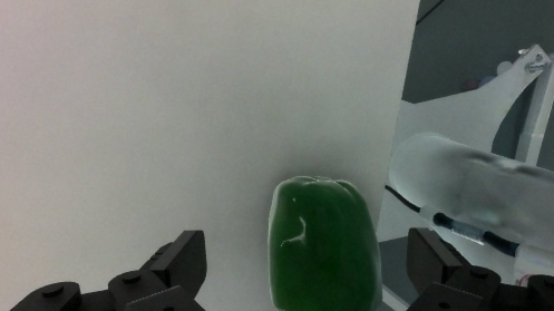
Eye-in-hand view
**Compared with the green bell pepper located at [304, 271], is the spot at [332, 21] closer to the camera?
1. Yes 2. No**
2

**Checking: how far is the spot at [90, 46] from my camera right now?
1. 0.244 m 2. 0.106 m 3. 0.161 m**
1

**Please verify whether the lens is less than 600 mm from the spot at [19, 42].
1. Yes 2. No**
1

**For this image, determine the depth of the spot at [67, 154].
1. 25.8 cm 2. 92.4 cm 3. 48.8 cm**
1

